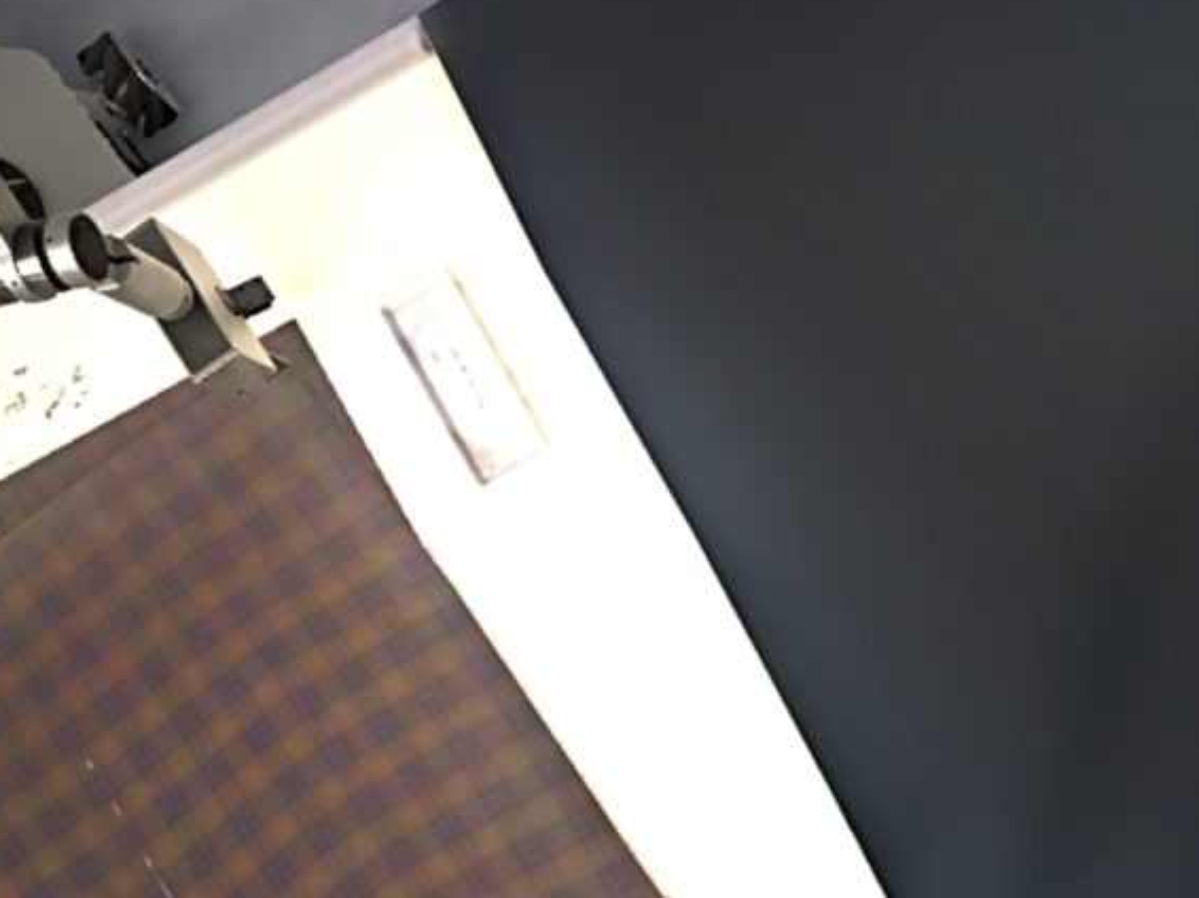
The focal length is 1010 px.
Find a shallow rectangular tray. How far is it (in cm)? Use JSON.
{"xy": [422, 327], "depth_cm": 105.4}
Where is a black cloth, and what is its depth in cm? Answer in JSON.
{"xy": [971, 195], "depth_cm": 100.0}
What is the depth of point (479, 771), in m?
1.001
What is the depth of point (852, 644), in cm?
97.0
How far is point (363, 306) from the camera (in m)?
1.066
